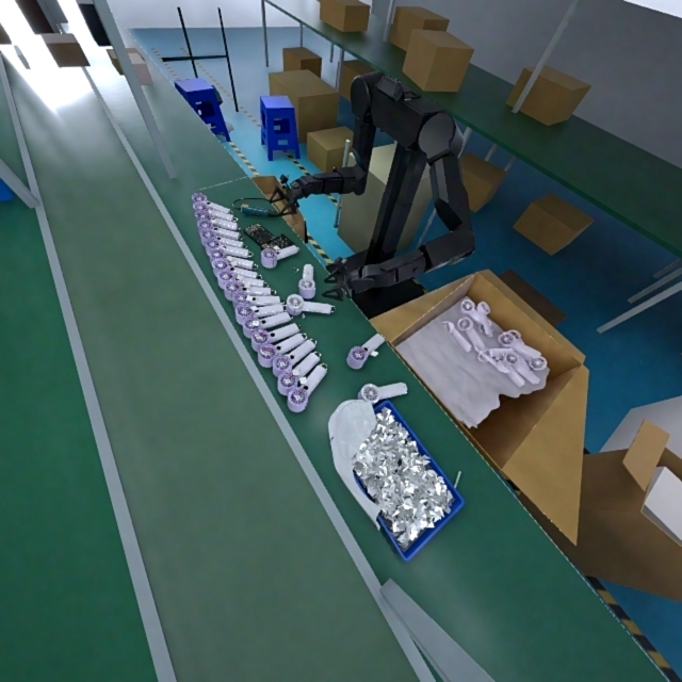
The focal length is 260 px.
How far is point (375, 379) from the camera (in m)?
0.95
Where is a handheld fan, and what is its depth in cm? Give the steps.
Position in the image: (297, 395)
Edge pixels: (291, 410), (318, 365)
Span in the image = sqrt((318 - 291)**2 + (410 - 365)**2) = 52 px
Real span ~ 17.8 cm
Depth = focal length * real span / span in the image = 260 * 17.8 / 52 = 89.0 cm
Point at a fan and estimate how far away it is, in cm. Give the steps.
Position in the image: (268, 256)
Edge pixels: (261, 261), (299, 248)
Span in the image = sqrt((299 - 261)**2 + (261 - 248)**2) = 40 px
Real span ~ 18.7 cm
Depth = focal length * real span / span in the image = 260 * 18.7 / 40 = 121.5 cm
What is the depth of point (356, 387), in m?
0.93
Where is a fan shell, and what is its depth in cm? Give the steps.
Position in the image: (297, 307)
Edge pixels: (286, 304), (330, 304)
Span in the image = 330 - 286 = 44 px
Real span ~ 17.2 cm
Depth = focal length * real span / span in the image = 260 * 17.2 / 44 = 101.6 cm
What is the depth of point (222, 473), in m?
0.76
